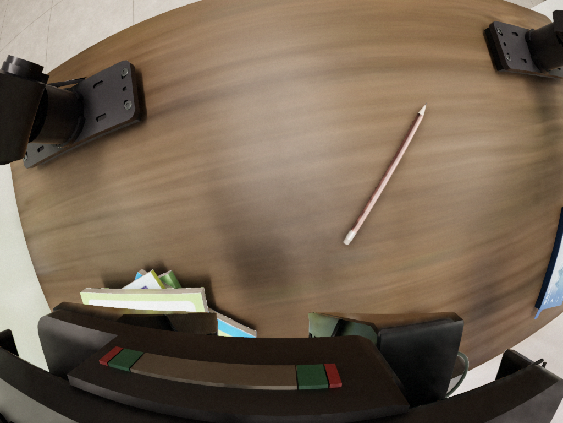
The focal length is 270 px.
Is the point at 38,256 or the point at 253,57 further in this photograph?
the point at 38,256

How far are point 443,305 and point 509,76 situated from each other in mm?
337

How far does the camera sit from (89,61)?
0.242 m

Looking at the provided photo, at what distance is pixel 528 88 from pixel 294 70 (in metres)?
0.355

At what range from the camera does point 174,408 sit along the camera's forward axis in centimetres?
2.2

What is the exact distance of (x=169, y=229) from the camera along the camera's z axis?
279 millimetres

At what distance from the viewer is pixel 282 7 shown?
0.237 metres

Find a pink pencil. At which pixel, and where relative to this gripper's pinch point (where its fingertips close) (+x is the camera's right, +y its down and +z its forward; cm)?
[402, 149], offset (13.6, -12.0, 14.1)

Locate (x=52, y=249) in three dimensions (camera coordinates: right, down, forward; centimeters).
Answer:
(-33.1, 5.5, 28.4)

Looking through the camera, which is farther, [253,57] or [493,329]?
[493,329]

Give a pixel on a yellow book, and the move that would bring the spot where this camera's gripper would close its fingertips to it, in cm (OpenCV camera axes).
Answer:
(146, 280), offset (-13.4, 1.7, 13.5)

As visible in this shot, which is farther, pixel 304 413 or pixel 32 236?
pixel 32 236

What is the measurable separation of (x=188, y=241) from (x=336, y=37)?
0.909ft

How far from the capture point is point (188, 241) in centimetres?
28.1

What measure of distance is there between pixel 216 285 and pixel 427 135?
29.2 cm

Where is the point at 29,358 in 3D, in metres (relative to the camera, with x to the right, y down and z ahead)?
(-0.366, 0.213, 0.222)

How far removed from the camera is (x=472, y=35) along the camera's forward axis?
0.777 feet

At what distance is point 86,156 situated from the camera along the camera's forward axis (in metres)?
0.263

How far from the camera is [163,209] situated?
0.275m
